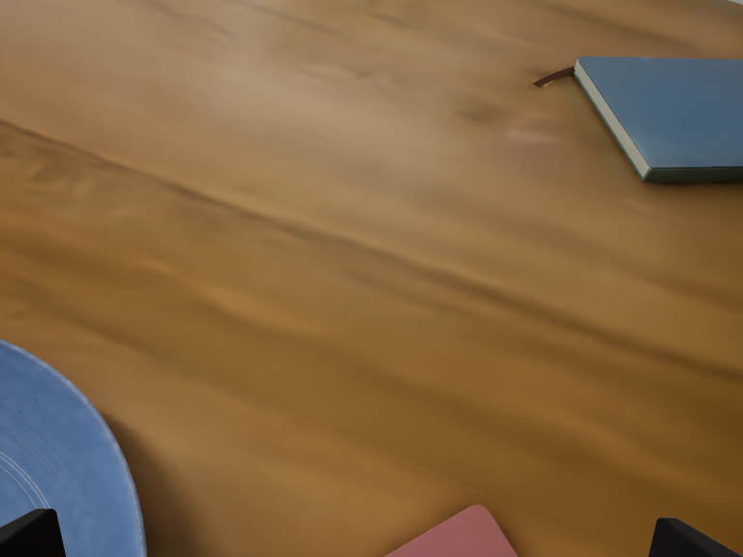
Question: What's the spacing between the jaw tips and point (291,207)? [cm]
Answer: Roughly 29.6 centimeters.

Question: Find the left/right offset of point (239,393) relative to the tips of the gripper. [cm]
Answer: 6.3 centimeters to the left.

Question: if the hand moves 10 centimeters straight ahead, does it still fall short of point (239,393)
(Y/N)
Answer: Y

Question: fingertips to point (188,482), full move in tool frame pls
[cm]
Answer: It's 7.9 centimeters to the left, 10.0 centimeters down and 13.5 centimeters forward.

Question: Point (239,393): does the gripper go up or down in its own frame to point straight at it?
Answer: For pointing at point (239,393), the required vertical shift in the end effector's frame is down.

